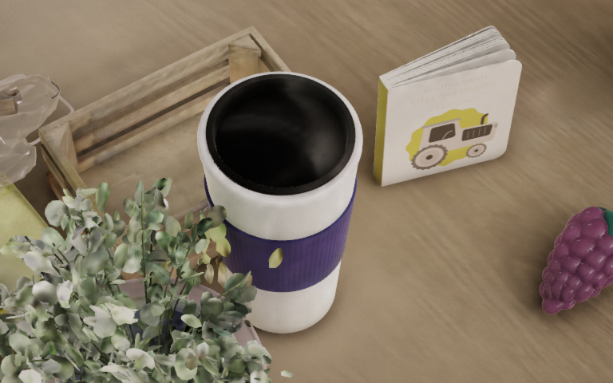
At what distance from the camera does the white cup @ (310, 270) appear (cm)? Tell me briefly. Answer: Depth: 77.2 centimetres.
Let me know the depth of point (132, 76). (Unit: cm) Tell me briefly. Answer: 96.5 centimetres, roughly.
Depth of the white book @ (462, 106) from the viewer (cm)? Answer in a sentence. Answer: I'd estimate 86.2 centimetres.
Check: point (222, 340) nearer than 88 centimetres to camera? Reply YES or NO. Answer: YES
